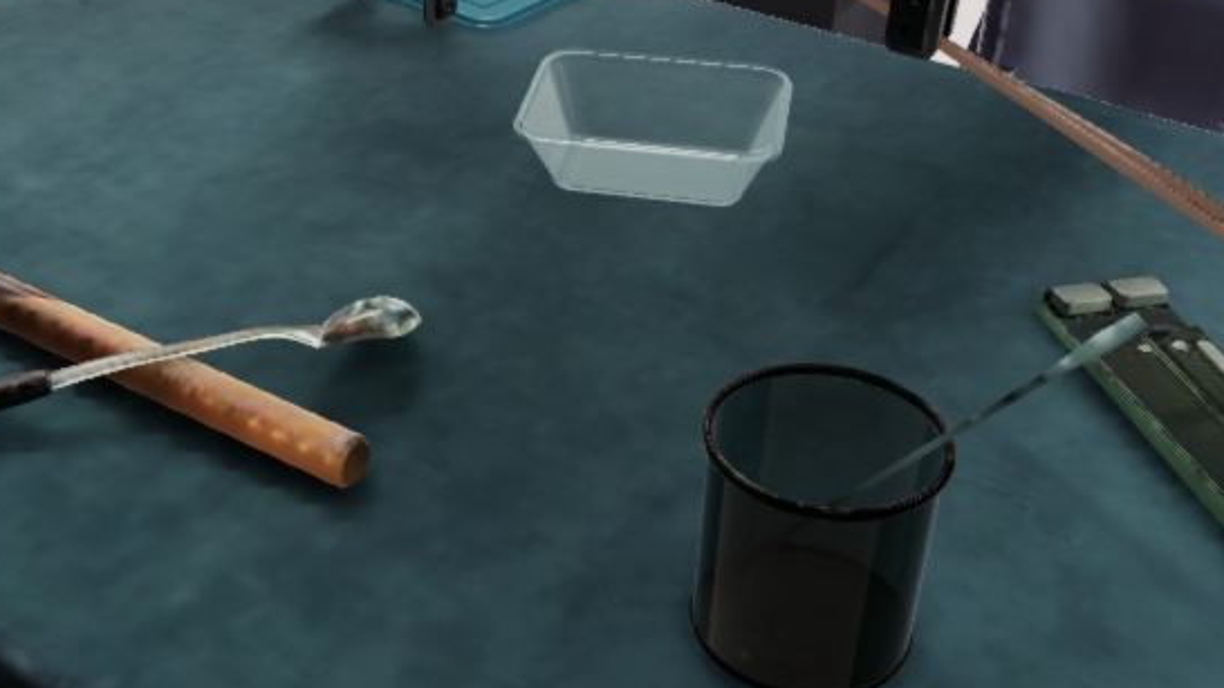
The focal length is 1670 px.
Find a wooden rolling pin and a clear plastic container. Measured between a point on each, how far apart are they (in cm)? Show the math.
Wooden rolling pin: pixel (198, 391), depth ≈ 75.4 cm
Clear plastic container: pixel (740, 110), depth ≈ 96.4 cm
Gap in the image plane ≈ 32.6 cm
Depth gap = 96.4 - 75.4 = 21.0 cm
Total distance = √(gap in the image plane² + depth gap²) = √(32.6² + 21.0²) = 38.8 cm
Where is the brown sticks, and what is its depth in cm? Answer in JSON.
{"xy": [1151, 173], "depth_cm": 67.2}
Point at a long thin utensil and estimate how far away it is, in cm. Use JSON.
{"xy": [1130, 321], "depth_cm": 54.1}
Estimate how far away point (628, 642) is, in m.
0.65
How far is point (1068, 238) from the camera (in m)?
0.88
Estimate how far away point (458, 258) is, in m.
0.88
